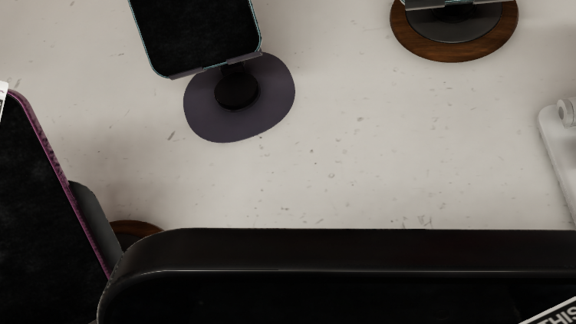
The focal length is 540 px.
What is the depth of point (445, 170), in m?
0.344
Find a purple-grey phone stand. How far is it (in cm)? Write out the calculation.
Position in the image: (256, 85)
Edges: (184, 114), (293, 81)
Apparent size = √((293 − 184)² + (114 − 81)²) = 114 px
Physical size ≈ 8.4 cm
Depth = focal length × physical size ÷ apparent size = 540 × 8.4 ÷ 114 = 39.8 cm
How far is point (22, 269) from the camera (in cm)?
26.1
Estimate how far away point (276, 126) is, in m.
0.382
